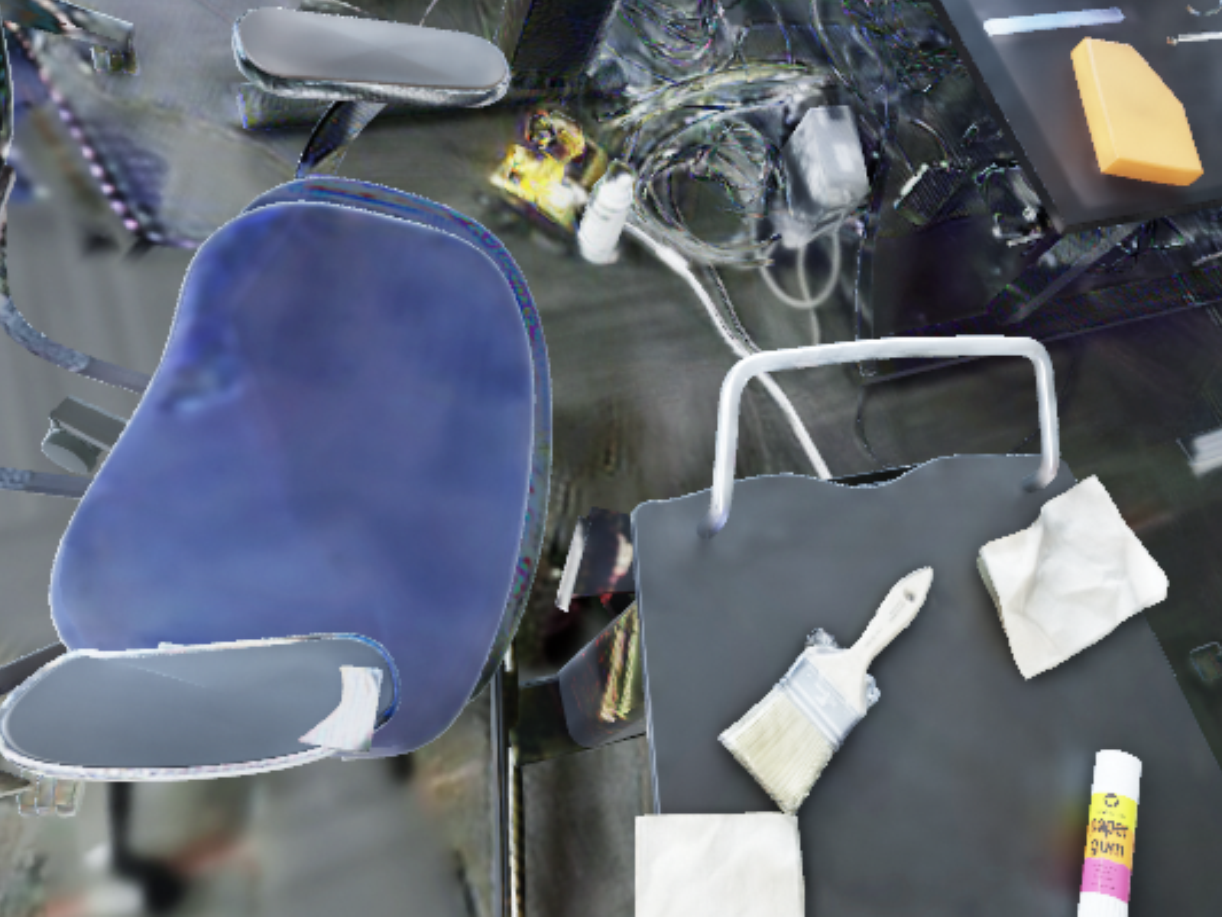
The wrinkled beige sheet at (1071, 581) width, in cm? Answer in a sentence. It's about 9.8 cm across.
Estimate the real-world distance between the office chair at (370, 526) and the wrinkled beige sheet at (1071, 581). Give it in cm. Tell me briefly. Estimated: 55.9 cm.
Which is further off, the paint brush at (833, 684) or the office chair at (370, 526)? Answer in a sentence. I'd go with the office chair.
